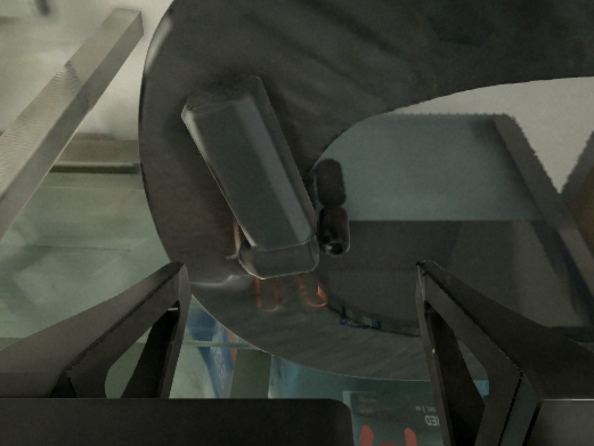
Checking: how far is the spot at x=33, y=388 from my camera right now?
about 8.0 cm
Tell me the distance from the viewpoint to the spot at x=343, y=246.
about 29.5 cm
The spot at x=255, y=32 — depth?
about 23.8 cm
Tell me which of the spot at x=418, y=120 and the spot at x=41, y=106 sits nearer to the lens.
the spot at x=418, y=120
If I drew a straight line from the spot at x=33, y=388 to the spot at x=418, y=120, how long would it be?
about 24.3 cm
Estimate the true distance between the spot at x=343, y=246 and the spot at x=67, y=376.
about 22.3 cm
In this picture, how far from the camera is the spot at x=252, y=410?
about 7.3 cm
